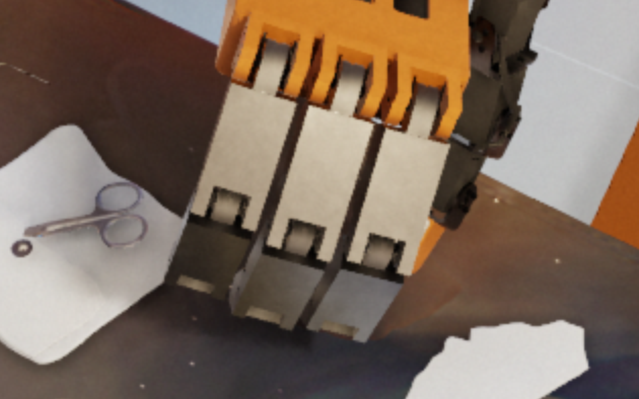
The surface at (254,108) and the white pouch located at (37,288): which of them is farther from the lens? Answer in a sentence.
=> From the camera's viewpoint, the farther of the surface at (254,108) and the white pouch located at (37,288) is the white pouch located at (37,288).
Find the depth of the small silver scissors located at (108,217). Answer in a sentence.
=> The distance from the camera to the small silver scissors located at (108,217) is 107.9 centimeters.
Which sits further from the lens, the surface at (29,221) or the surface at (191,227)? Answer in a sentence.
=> Between the surface at (191,227) and the surface at (29,221), the one lying at greater depth is the surface at (29,221).
